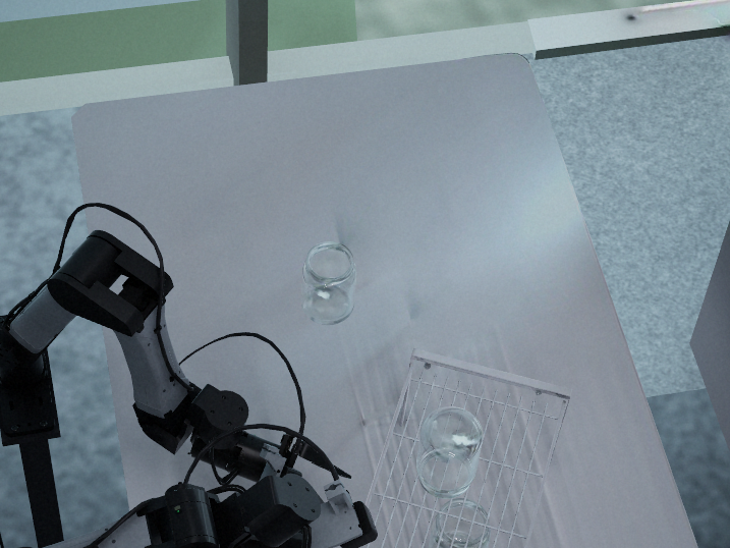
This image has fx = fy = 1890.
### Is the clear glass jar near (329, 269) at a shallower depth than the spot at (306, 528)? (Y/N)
N

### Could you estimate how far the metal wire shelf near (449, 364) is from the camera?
about 8.2 feet

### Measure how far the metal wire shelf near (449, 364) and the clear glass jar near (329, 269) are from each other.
about 1.1 feet

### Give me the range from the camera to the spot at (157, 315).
about 7.7 feet

